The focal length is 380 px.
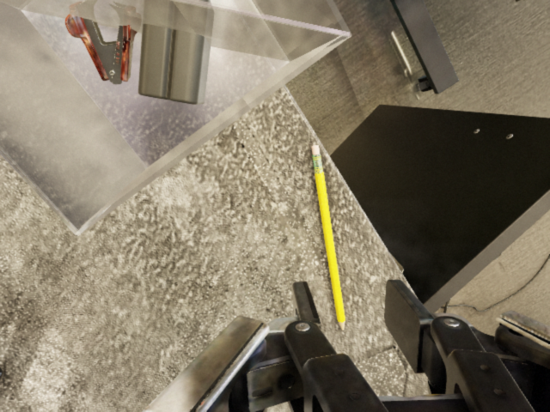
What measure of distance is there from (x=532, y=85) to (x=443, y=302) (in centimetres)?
110.0

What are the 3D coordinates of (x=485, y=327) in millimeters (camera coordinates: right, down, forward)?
(803, 464, 1451)

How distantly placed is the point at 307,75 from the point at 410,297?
3.510 feet

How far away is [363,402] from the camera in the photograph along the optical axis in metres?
0.082

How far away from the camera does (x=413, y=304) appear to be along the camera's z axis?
14.1cm

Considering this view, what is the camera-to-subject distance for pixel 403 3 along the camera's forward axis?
1.010 m

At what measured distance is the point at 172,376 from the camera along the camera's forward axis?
38.2 cm

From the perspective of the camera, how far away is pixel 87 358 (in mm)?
367

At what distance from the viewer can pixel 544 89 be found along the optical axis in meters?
1.206

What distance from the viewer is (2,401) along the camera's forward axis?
37.2cm

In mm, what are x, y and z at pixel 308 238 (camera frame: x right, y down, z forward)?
(31, 30, 352)

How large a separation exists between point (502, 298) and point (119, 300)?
148.1cm

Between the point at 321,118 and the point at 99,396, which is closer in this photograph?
the point at 99,396

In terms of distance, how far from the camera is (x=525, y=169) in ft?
1.492

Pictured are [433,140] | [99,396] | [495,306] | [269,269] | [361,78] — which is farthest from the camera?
[495,306]

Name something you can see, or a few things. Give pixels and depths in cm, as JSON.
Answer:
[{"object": "dark grey block", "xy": [172, 56], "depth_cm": 24.2}, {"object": "yellow pencil", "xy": [320, 174], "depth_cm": 32.8}]

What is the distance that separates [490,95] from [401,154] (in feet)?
2.214

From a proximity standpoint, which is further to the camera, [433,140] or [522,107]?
[522,107]
